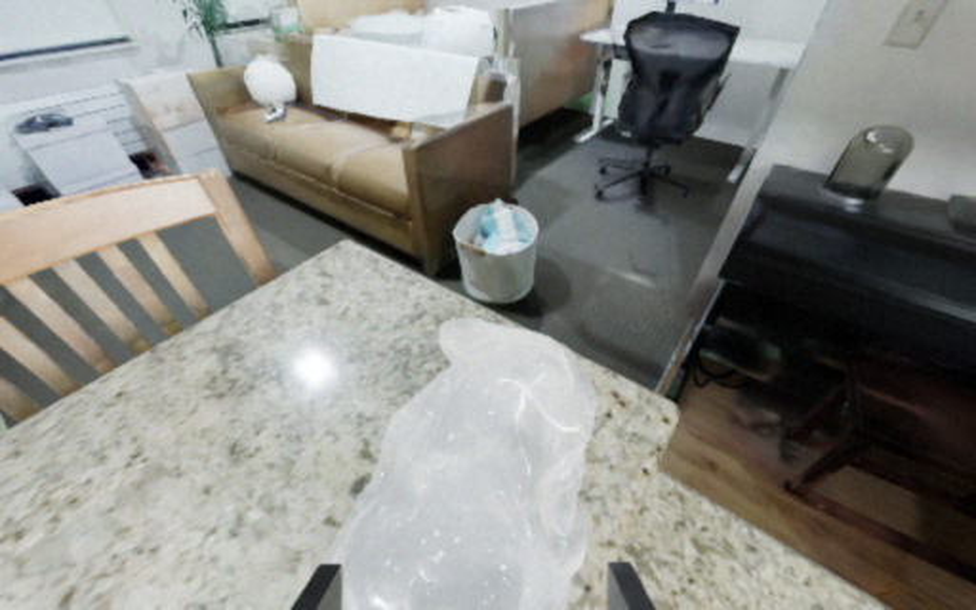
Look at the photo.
1. What vertical jog, in the gripper's frame, puts the fingertips in line with point 124,397 (millimetres)?
8 mm up.
2. What is the distance between the camera and point 124,397 (millimetres)?
388 mm, roughly.
3. what sideways move puts the gripper in line with point 326,448 (millimetres)?
Just about 140 mm to the left.
4. To center the gripper on point 704,515, go left or right?
Right, no doubt.
5. How far must the jaws travel forward to reach the level of point 704,515 (millimetres)?
Roughly 278 mm ahead of the tips.
6. What's the along-axis gap between the gripper tips and point 326,448 (millimetres)?
It's 209 mm.
7. How big is the sideways gap from the hand to point 124,397, and which way (millimetres)?
About 357 mm to the left.
